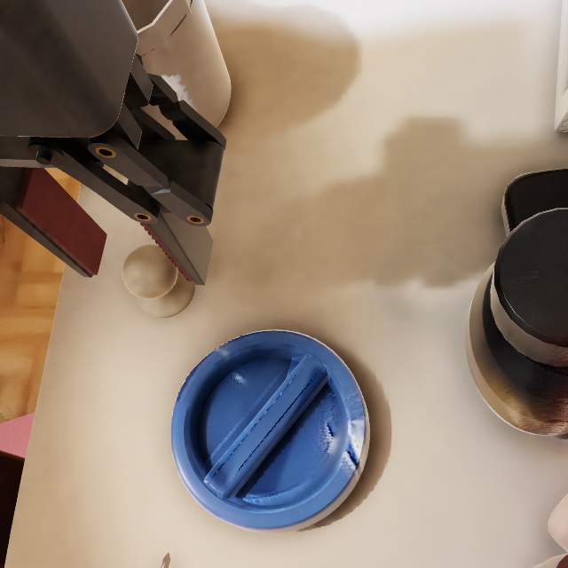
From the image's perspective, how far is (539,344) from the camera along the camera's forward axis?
0.236m

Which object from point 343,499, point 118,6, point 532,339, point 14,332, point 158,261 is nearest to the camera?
point 118,6

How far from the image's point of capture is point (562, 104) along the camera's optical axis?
355mm

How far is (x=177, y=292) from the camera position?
0.362m

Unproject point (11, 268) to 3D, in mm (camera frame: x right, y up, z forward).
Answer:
(-566, 32, 1554)

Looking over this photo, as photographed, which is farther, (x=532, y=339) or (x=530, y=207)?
(x=530, y=207)

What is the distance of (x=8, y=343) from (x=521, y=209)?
1.335 m

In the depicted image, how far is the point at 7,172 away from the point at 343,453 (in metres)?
0.173

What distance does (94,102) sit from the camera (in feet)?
0.643

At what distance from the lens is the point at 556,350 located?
0.235 metres

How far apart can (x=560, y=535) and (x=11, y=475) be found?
887 millimetres

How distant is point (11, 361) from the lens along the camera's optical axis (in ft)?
4.835

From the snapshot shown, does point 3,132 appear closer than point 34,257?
Yes

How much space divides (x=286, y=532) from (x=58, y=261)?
1316 millimetres

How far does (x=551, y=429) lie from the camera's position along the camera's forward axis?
0.277 m

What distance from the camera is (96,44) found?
0.192 meters

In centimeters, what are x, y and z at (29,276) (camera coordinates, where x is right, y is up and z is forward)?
(-52.2, 1.5, 153.8)

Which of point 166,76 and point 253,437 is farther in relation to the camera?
point 166,76

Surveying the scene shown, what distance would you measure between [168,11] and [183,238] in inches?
3.96

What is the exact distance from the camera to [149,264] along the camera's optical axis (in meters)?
0.341

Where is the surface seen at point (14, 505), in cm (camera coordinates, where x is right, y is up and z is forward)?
(-35.7, -29.4, 99.4)

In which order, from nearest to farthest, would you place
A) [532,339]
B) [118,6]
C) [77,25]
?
[77,25], [118,6], [532,339]

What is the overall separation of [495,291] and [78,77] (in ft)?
0.467
